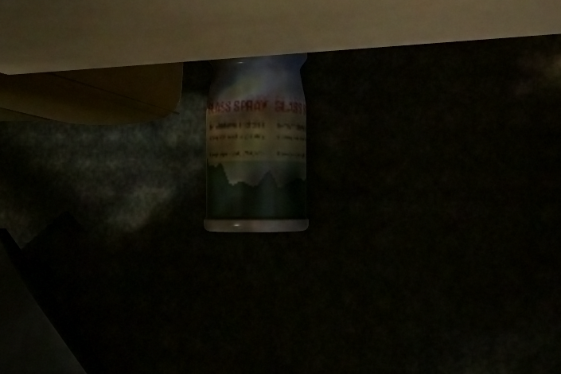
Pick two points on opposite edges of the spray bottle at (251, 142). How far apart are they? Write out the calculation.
Physical size ≈ 8.1 cm
Opposite edges: (206, 143), (306, 142)
Apparent size = sqrt((306 - 206)^2 + (143 - 142)^2) = 100 px
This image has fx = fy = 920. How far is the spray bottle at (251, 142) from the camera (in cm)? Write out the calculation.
Distance = focal length * physical size / apparent size = 920 * 8.1 / 100 = 74.5 cm
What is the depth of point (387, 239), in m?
0.780
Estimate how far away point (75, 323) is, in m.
0.828
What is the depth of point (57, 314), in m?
0.761
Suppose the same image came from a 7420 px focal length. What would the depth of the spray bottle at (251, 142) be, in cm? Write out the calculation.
Distance = focal length * physical size / apparent size = 7420 * 8.1 / 100 = 601.0 cm
